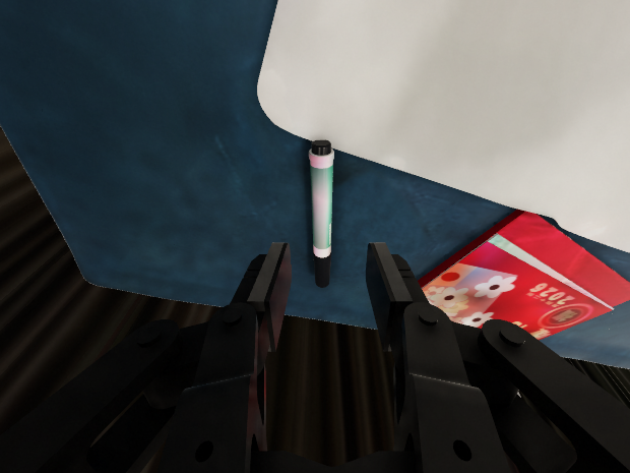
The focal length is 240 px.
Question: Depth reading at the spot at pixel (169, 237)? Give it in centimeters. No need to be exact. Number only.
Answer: 22

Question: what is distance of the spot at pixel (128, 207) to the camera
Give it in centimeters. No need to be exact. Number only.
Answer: 19

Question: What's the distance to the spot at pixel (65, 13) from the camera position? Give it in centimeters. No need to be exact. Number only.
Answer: 11

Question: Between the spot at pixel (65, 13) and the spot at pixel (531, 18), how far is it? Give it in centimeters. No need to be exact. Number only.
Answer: 22

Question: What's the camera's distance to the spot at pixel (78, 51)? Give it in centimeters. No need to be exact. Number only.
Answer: 12

